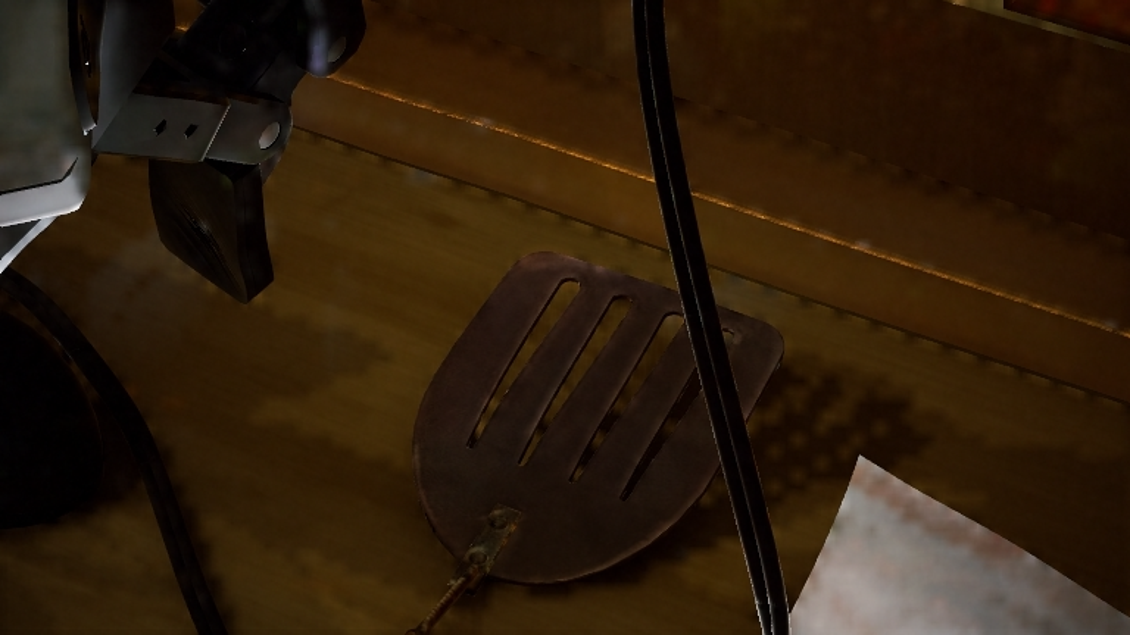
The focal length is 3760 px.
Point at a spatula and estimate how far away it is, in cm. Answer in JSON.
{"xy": [552, 528], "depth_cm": 82.2}
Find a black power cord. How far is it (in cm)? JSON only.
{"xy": [717, 406], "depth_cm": 64.5}
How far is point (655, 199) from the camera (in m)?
0.938
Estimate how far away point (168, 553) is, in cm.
82.2
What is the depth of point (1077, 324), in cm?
88.0
